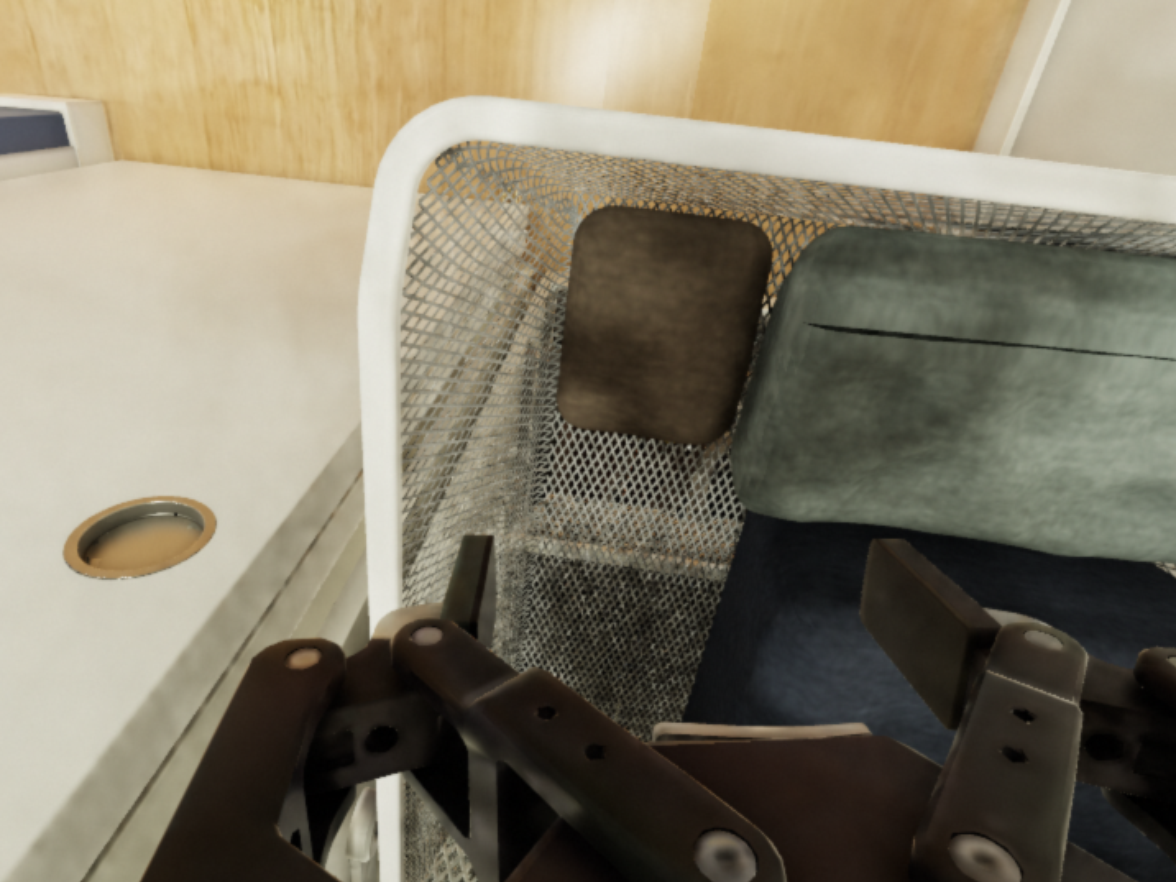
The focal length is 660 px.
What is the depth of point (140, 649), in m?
0.25
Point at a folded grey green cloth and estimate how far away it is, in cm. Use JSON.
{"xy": [953, 437], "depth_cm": 27.2}
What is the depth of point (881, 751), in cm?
8.8
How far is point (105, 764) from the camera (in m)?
0.22
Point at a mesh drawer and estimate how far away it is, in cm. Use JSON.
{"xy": [905, 168], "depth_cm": 17.9}
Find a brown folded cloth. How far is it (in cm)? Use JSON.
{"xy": [690, 340], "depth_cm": 29.6}
